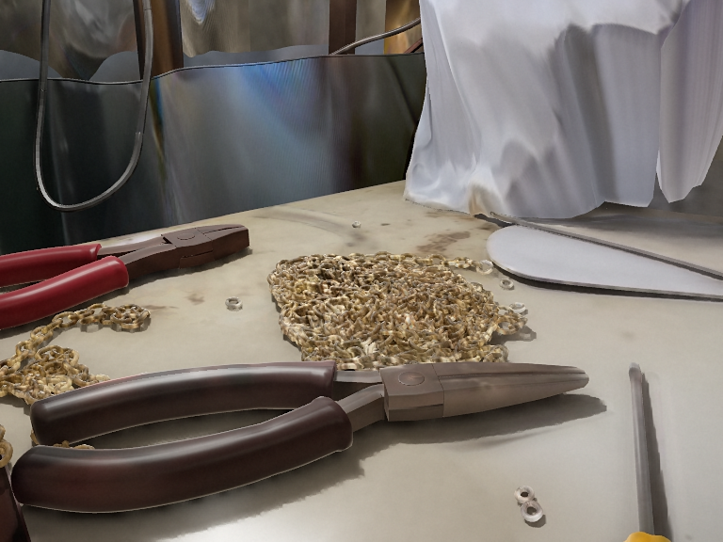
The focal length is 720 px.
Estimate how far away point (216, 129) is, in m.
0.424
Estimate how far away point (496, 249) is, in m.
0.326
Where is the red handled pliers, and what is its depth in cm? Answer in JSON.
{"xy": [69, 265], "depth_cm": 30.9}
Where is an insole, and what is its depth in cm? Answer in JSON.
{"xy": [613, 228], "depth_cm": 34.6}
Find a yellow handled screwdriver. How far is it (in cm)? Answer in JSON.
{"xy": [643, 463], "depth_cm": 18.2}
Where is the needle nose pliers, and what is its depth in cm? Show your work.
Position in the image: (334, 399)
Endpoints: (13, 467), (533, 363)
Size in pixels = √((533 - 13)² + (467 - 363)²) = 530 px
Actual size ≈ 14.7 cm
Distance = focal length × actual size / size in pixels = 720 × 14.7 / 530 = 20.0 cm
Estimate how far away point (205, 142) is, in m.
0.424
